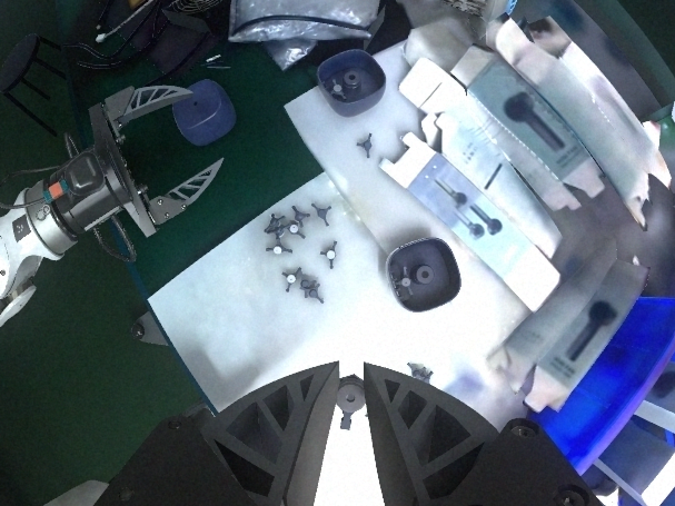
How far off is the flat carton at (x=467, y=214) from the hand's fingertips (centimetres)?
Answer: 37.6
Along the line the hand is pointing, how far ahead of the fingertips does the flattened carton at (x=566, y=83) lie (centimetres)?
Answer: 25.4
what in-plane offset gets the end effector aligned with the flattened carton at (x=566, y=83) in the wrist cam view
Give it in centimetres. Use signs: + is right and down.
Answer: [27.2, -23.2]
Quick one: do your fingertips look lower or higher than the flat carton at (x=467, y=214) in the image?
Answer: lower
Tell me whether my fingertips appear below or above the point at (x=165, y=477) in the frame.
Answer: above
